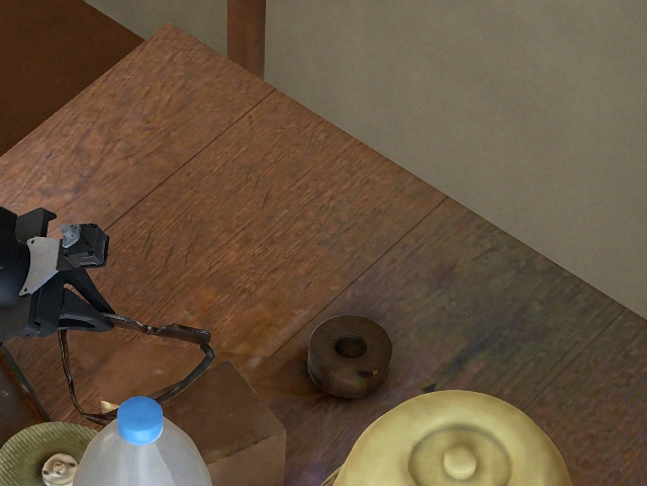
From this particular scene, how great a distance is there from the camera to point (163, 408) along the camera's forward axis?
2.205 meters

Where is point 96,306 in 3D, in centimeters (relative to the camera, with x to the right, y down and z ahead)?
(-17.6, 4.9, 215.8)

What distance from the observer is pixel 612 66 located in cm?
304.6

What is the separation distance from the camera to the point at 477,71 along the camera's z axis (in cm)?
321.0

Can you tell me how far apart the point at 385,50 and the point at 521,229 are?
269 mm

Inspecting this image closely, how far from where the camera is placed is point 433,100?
3300mm

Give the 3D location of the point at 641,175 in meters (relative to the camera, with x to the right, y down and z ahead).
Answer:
(0.356, -0.075, 3.123)

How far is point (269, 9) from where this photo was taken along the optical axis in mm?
3413

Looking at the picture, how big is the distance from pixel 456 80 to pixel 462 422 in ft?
3.877

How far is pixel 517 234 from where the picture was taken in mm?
3345

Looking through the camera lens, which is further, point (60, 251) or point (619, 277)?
point (619, 277)

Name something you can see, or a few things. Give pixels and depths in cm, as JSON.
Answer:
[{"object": "dark brown ring", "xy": [339, 345], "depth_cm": 232.7}]

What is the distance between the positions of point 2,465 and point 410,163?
52.52 inches

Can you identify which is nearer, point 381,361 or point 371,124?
point 381,361

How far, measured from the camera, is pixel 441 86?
3.273m

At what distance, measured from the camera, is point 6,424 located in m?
2.201

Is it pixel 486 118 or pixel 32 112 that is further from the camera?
pixel 486 118

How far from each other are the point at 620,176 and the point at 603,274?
0.172 m
